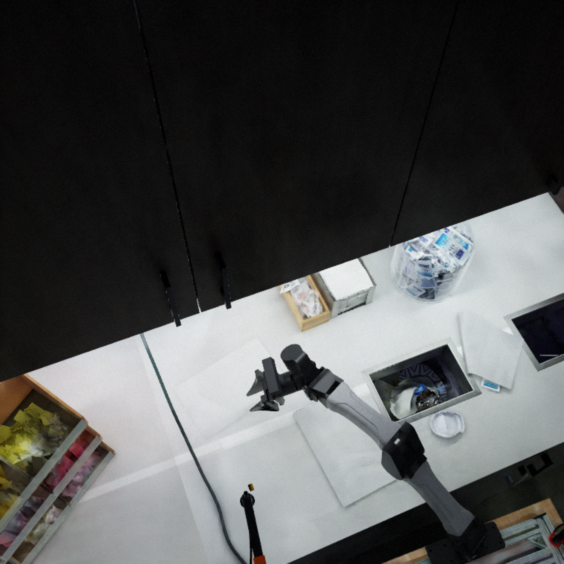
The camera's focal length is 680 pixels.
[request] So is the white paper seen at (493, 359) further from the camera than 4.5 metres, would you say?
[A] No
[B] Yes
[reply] [A]
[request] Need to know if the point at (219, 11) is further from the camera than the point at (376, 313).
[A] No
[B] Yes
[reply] [A]
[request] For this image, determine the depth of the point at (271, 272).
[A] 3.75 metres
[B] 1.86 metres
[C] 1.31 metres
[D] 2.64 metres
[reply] [C]
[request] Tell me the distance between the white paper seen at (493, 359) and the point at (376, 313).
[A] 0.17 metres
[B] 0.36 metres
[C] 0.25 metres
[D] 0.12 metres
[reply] [B]
